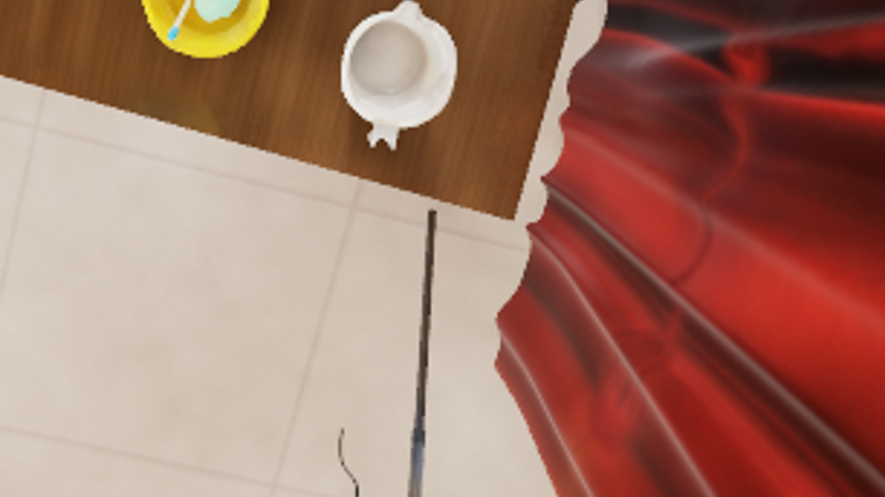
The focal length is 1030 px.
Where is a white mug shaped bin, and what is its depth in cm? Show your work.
Pixel: (391, 76)
Edge pixels: (348, 101), (453, 41)
Size in the image = sqrt((453 - 348)^2 + (101 - 41)^2) = 121 px
True size: about 12.4 cm
Depth = focal length * true size / size in the image = 1030 * 12.4 / 121 = 105.6 cm
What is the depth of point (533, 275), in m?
1.920
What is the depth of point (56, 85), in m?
1.146
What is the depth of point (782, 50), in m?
1.206
